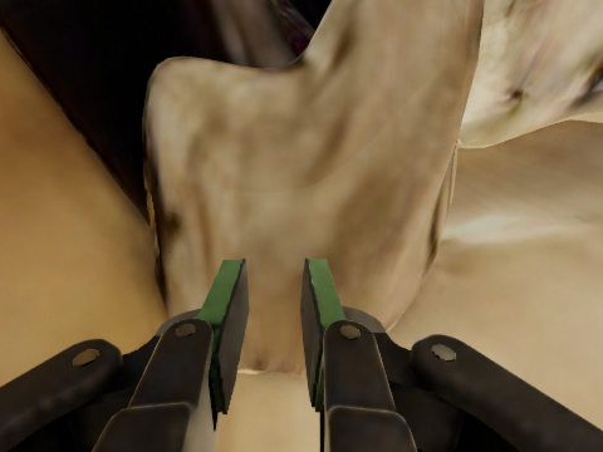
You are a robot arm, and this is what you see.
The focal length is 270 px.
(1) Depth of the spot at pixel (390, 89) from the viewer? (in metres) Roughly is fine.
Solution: Depth: 0.11 metres.
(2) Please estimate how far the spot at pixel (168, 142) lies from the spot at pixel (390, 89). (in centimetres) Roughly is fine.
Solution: About 13 centimetres.
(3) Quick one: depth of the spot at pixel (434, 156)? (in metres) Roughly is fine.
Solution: I'd say 0.12 metres.
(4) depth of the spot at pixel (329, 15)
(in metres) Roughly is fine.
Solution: Approximately 0.15 metres.
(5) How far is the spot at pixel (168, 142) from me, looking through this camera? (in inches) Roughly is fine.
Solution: The camera is 6 inches from the spot at pixel (168, 142).
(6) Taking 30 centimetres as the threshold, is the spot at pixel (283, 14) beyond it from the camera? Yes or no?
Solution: No.
